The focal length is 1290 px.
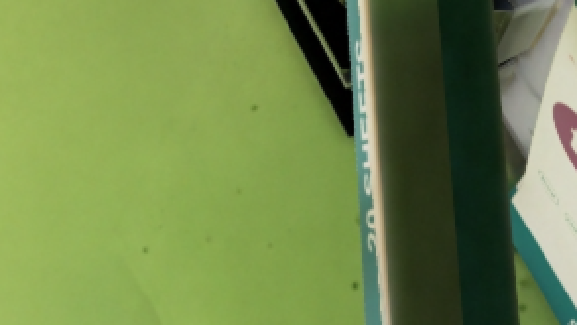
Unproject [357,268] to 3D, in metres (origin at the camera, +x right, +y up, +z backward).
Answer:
(0.042, -0.064, -0.781)

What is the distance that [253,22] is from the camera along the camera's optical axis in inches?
32.77

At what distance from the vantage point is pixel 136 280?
0.79 m

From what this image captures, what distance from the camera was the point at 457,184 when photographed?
0.196 feet

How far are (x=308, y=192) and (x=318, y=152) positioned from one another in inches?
1.02

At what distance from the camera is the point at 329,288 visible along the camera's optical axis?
0.78 meters

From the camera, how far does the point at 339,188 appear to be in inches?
31.34

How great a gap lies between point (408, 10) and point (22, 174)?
0.78 meters

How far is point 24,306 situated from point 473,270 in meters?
0.76

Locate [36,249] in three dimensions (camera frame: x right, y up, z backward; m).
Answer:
(-0.151, -0.052, -0.803)

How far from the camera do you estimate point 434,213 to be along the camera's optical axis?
0.06 metres

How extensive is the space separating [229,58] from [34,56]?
124 millimetres

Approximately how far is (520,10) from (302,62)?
0.29m

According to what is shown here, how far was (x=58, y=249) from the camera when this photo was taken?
80.1cm

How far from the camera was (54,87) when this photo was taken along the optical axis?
83.2 centimetres

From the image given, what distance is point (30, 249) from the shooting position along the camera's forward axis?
2.635 ft

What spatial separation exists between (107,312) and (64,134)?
116 mm

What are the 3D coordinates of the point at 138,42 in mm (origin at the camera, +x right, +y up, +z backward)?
(-95, 77, -835)
